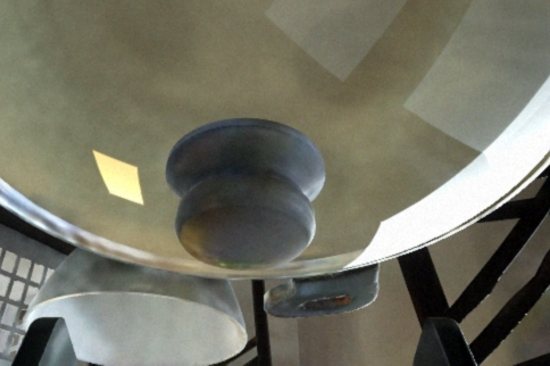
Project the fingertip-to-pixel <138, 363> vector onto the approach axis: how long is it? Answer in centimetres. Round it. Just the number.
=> 17
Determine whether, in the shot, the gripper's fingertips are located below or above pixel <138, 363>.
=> above
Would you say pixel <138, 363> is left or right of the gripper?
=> left
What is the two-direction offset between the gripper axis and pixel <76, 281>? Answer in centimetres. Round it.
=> left by 10 / down by 11
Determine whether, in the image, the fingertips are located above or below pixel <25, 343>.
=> above
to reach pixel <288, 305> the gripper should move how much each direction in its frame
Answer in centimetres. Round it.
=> right by 3 / down by 17 / forward by 15
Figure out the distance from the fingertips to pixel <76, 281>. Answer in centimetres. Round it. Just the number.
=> 20
